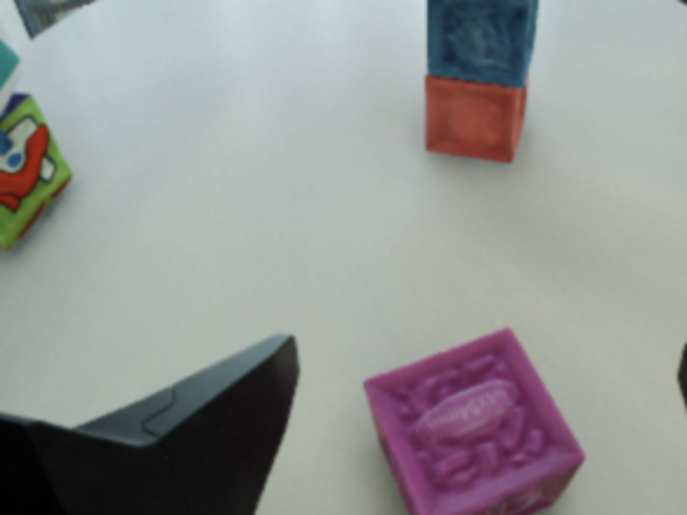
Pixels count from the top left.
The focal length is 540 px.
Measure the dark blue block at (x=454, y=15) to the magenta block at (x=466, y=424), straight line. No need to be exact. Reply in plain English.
20 centimeters
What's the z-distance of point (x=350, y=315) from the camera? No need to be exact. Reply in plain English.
I'd estimate 25 centimeters.
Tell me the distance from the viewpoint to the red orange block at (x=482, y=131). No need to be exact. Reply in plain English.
It's 30 centimeters away.
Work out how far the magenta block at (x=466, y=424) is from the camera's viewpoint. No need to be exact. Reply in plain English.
About 16 centimeters from the camera.
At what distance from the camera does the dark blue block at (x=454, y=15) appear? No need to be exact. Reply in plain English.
Depth: 25 centimeters.
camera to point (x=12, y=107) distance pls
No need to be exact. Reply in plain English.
About 30 centimeters.
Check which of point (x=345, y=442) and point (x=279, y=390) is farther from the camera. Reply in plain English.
That would be point (x=345, y=442).
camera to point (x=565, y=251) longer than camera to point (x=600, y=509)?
yes
